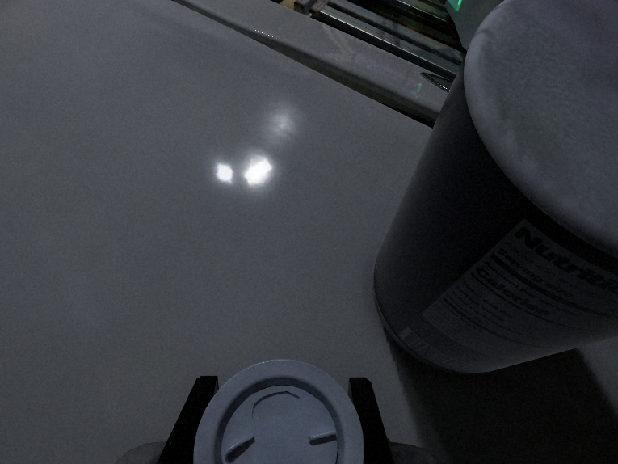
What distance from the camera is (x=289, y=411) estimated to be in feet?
0.341

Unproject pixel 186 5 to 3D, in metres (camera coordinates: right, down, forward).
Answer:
(-0.099, -0.183, 0.327)

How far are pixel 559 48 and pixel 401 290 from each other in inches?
3.79

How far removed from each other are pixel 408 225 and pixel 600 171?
64mm

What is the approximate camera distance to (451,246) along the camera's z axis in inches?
4.34

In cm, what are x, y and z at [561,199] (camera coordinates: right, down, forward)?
(4.7, -0.6, 7.5)

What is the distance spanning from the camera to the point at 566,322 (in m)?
0.101

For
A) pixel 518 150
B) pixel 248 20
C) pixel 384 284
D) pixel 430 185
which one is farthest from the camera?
pixel 248 20

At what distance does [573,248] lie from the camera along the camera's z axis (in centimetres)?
7.7

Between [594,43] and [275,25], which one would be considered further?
[275,25]

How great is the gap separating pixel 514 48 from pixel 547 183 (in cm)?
3.6

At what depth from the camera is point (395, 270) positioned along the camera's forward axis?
0.160m

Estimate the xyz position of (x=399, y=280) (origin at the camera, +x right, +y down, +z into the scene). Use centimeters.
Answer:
(3.5, 1.9, 15.8)

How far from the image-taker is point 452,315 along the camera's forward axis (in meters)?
0.134

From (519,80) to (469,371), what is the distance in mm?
137

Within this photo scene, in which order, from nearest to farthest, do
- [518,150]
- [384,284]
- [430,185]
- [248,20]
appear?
[518,150] → [430,185] → [384,284] → [248,20]

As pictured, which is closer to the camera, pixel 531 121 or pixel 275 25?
pixel 531 121

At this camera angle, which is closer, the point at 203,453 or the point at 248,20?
the point at 203,453

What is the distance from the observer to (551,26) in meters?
0.096

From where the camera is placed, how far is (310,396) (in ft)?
0.344

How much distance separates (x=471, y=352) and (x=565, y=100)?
9.8 cm

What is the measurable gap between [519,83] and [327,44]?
0.278m

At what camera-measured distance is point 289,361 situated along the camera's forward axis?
4.16 inches
